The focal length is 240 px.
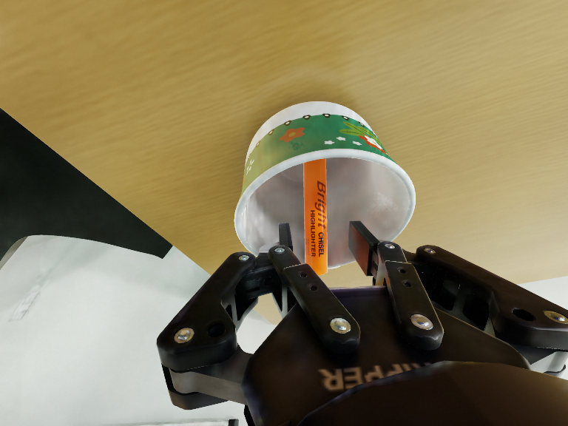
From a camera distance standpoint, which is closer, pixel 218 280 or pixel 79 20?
pixel 218 280

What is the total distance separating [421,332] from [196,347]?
2.60 inches

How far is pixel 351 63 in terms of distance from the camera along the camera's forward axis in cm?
17.0

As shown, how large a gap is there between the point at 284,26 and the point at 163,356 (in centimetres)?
18.5

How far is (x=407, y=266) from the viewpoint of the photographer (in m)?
0.100

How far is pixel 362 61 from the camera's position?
0.169m

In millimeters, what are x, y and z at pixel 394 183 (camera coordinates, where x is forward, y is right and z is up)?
(156, 73, 20)

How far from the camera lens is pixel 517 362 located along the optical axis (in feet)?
0.218

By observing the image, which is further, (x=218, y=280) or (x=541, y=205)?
(x=541, y=205)

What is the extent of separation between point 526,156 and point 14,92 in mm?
449

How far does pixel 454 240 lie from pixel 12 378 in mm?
1301

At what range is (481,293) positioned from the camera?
9.7 centimetres

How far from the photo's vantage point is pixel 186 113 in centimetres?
19.0

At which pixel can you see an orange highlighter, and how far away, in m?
(313,240), 0.181 m

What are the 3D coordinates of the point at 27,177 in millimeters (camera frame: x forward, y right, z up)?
(588, -637, 89)

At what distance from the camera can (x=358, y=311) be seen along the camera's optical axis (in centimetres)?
8.5

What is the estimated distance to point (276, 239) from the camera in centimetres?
20.3

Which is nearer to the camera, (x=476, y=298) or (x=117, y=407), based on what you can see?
(x=476, y=298)
